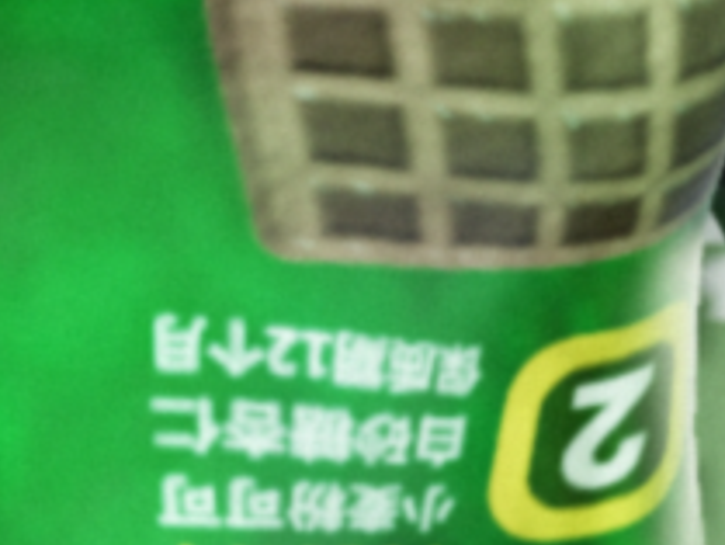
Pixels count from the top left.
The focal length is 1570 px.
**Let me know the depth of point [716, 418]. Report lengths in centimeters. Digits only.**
10.0

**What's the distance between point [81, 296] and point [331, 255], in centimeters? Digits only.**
1.1

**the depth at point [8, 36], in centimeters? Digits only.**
5.8

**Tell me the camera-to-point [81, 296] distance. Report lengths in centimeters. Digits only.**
6.4

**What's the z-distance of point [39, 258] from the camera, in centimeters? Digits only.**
6.3

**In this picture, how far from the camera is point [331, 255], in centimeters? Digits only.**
6.3

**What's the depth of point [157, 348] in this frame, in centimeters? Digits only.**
6.6

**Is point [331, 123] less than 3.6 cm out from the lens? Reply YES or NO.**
NO

